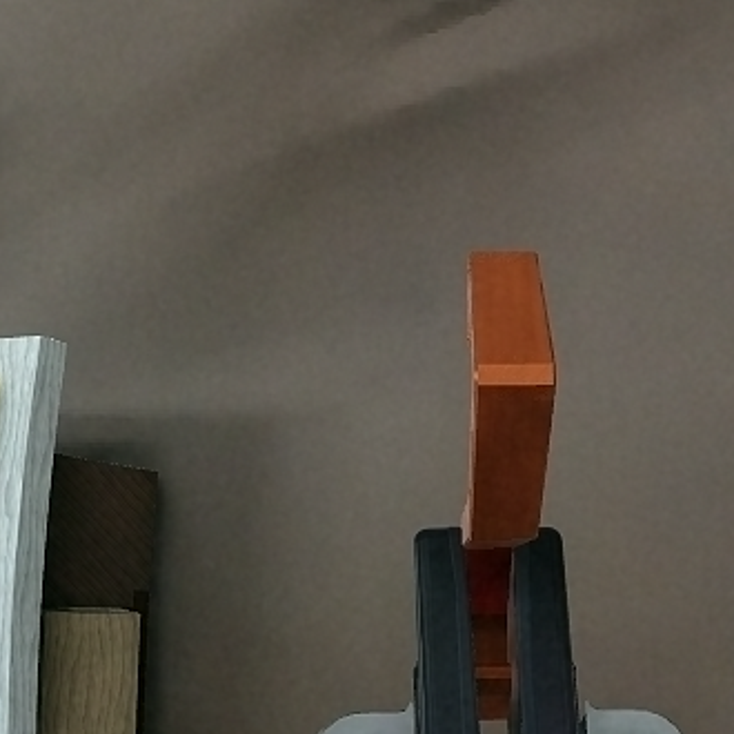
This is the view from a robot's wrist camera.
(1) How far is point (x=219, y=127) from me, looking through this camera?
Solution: 386 millimetres.
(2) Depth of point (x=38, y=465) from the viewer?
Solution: 284 millimetres.
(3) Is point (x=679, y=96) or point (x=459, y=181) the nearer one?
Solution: Point (x=679, y=96).
